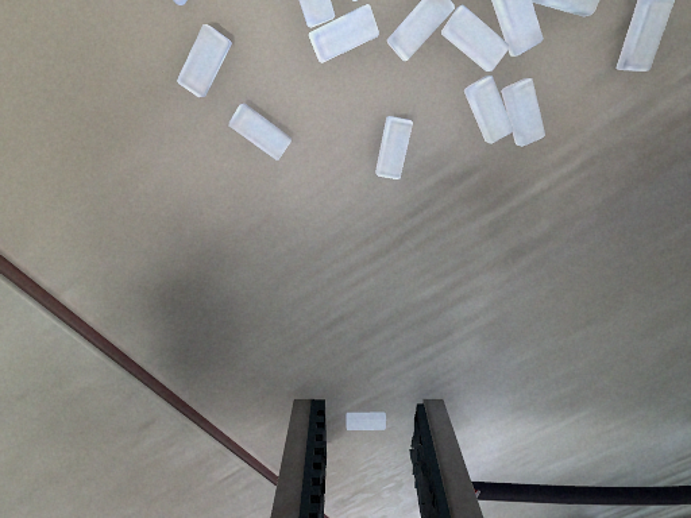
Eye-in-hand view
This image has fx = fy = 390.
real distance the whitish rectangular block at column 405, row 39 to the black cable at column 531, row 494: 14.1cm
the black cable at column 531, row 494 or the whitish rectangular block at column 405, row 39 farther away: the black cable
pixel column 598, row 2 observed depth: 7.1cm
depth reading for pixel column 437, row 455: 9.6cm
farther one between pixel column 215, row 70 and pixel column 312, row 440: pixel column 312, row 440
